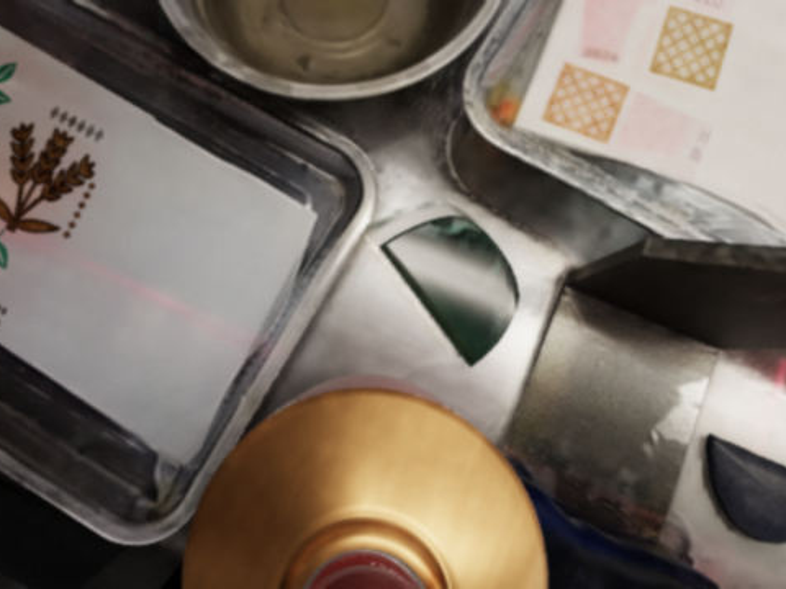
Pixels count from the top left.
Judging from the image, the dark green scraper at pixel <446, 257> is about 8.4 cm long.
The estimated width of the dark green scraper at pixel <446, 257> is 5.9 cm.
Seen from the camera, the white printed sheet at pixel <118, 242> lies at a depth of 28.4 cm.
